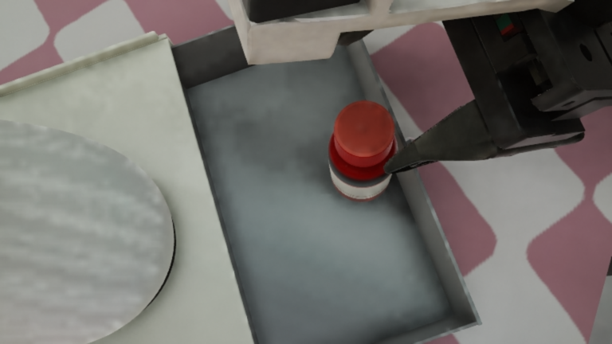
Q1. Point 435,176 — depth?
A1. I'd estimate 331 millimeters.

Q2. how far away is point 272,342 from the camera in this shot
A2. The camera is 307 millimeters from point 272,342.

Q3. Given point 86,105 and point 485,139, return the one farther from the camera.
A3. Point 86,105 is deeper.

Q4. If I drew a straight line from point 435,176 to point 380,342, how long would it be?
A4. roughly 124 millimeters

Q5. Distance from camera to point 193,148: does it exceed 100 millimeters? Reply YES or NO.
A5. YES

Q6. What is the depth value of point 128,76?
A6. Looks like 299 millimeters.

